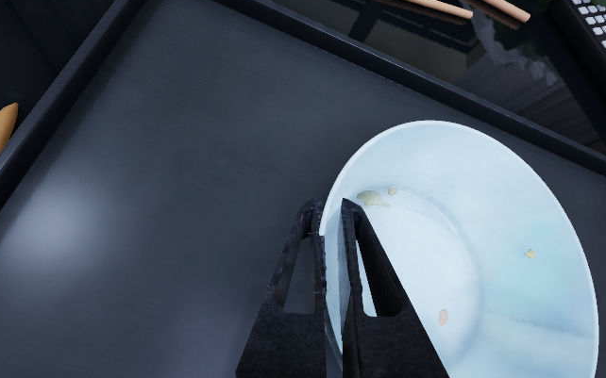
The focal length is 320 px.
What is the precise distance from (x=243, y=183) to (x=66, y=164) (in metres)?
0.075

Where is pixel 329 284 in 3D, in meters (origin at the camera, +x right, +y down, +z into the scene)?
(0.012, 0.042, 0.142)

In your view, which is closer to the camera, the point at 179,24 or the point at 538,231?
the point at 538,231

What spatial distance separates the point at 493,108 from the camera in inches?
8.01

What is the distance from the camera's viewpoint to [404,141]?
13.3 centimetres

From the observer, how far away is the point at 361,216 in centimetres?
11.3

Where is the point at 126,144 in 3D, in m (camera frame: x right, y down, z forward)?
(-0.081, -0.021, 0.150)

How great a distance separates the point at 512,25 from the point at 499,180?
0.204 meters

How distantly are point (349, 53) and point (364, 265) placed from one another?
5.44 inches

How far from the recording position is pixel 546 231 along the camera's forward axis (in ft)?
0.465

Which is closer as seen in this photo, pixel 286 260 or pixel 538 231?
pixel 286 260

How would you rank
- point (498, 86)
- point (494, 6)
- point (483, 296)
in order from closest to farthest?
point (483, 296)
point (498, 86)
point (494, 6)

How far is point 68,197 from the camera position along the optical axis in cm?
13.6

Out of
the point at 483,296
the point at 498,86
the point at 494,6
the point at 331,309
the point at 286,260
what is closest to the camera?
the point at 286,260

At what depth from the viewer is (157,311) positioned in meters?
0.132

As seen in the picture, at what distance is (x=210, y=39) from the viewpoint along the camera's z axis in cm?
17.9

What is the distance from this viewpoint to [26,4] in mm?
164

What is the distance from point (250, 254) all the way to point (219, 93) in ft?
0.280

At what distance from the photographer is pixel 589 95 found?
0.887 feet

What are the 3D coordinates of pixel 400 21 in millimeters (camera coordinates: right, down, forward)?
(72, -124, 236)

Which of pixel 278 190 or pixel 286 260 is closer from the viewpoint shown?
pixel 286 260

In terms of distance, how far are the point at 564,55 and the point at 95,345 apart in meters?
0.387

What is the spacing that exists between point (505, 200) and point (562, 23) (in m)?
0.243
